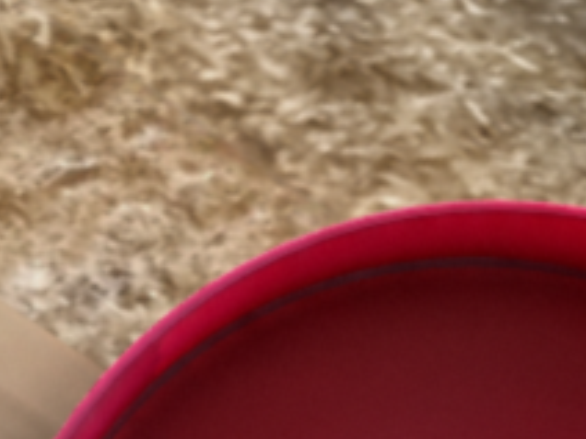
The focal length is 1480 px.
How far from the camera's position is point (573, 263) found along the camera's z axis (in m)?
0.19

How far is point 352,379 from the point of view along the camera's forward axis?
184 mm

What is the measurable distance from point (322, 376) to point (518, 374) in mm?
24

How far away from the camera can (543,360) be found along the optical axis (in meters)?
0.19

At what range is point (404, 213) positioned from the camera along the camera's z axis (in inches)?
6.92

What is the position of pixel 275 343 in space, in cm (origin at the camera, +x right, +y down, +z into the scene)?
(-0.2, 1.5, 18.5)

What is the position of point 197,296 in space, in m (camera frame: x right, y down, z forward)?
(-0.011, 0.009, 0.170)

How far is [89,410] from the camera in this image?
0.538ft

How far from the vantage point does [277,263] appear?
0.569 ft

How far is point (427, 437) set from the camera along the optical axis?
182 mm

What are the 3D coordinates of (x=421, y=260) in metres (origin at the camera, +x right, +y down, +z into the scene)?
(0.016, 0.005, 0.190)

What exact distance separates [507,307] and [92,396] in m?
0.06

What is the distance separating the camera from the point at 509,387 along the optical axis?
0.19 meters

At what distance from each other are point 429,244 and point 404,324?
0.01 m

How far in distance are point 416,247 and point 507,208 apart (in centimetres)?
1.4

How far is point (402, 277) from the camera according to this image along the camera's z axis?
7.46 inches

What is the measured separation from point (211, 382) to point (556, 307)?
0.04 metres

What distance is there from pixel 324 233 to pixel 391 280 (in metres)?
0.02
